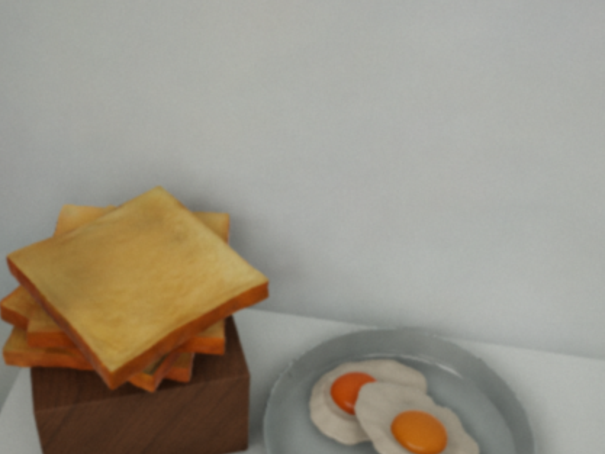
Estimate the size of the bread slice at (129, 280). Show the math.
Real size ≈ 11.5 cm
Edge pixels: (56, 324), (213, 231)
Apparent size = √((213 - 56)² + (324 - 231)²) = 182 px
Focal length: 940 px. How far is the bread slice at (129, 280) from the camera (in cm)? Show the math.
Depth = focal length · real size / apparent size = 940 · 11.5 / 182 = 59.4 cm
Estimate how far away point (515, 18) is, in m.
0.541
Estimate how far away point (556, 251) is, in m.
0.649
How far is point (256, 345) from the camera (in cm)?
70.6
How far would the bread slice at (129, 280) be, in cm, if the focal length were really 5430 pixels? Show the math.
Depth = focal length · real size / apparent size = 5430 · 11.5 / 182 = 343.1 cm
